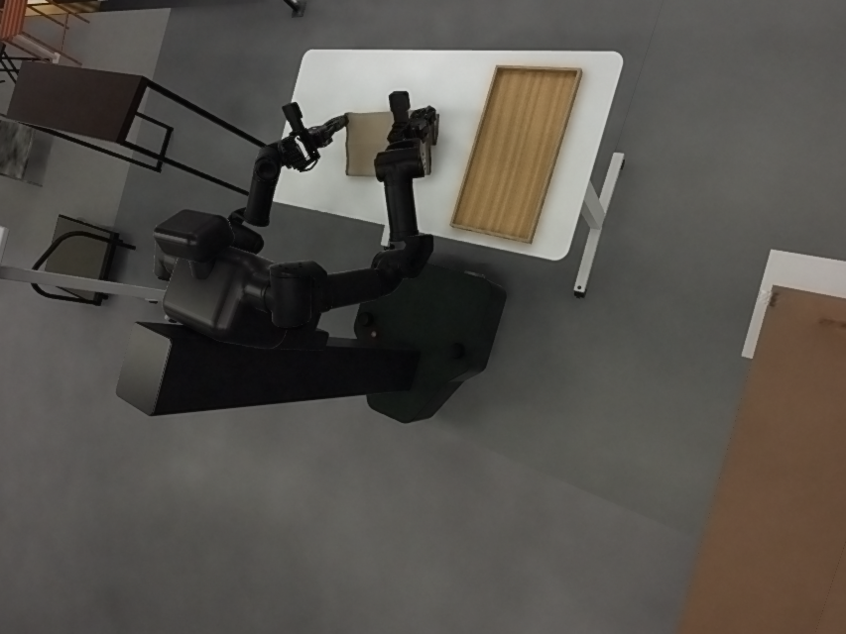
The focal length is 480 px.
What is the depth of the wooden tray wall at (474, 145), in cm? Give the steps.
True size ≈ 48.6 cm
Edges: (452, 223), (497, 67)
Apparent size = √((497 - 452)² + (223 - 67)²) = 162 px
Distance = focal length × true size / apparent size = 480 × 48.6 / 162 = 144.0 cm
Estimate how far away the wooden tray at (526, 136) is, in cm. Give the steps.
True size ≈ 48.2 cm
Edges: (491, 231), (538, 72)
Apparent size = √((538 - 491)² + (231 - 72)²) = 166 px
Distance = focal length × true size / apparent size = 480 × 48.2 / 166 = 139.4 cm
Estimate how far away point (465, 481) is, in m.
2.209
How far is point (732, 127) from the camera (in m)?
1.863
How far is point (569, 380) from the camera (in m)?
2.044
